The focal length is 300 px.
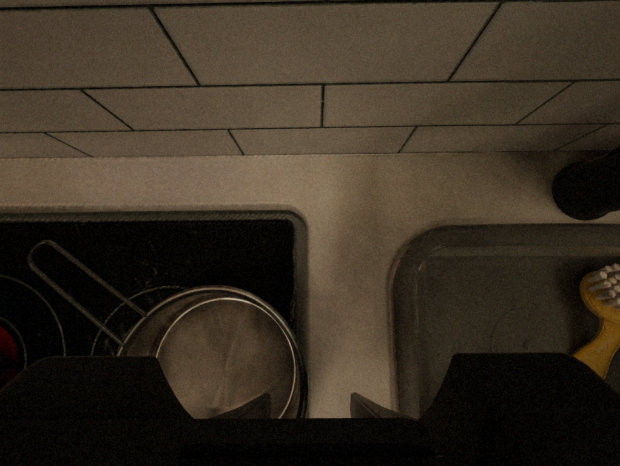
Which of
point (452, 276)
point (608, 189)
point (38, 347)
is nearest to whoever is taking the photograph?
point (608, 189)

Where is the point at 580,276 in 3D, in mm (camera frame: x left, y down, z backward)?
(-221, 36, -245)

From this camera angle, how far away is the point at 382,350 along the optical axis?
0.178 metres

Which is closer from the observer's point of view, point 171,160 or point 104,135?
point 104,135

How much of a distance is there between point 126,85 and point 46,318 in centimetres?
15.1

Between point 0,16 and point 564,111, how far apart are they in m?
0.218

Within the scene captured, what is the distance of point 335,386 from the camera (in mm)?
176

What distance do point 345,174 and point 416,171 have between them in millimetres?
45

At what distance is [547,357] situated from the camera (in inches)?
1.79

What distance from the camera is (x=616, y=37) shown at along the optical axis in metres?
0.096

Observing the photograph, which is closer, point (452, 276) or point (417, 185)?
point (417, 185)

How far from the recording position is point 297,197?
190mm

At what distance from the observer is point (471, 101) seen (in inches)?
5.23

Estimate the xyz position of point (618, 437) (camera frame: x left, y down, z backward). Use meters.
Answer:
(-0.041, 0.027, -0.039)

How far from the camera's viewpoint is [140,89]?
0.122m

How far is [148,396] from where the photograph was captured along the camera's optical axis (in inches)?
1.78

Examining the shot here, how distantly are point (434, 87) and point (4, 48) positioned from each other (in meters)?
0.154
